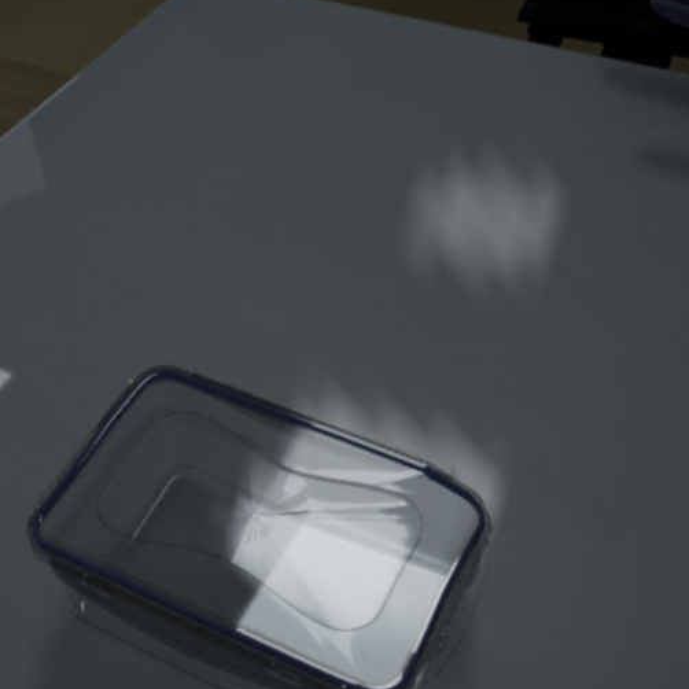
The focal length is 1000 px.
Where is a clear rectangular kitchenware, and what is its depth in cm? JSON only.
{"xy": [234, 555], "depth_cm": 45.3}
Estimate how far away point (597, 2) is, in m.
0.956
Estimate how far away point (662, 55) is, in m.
1.709
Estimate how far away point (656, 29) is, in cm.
100.9
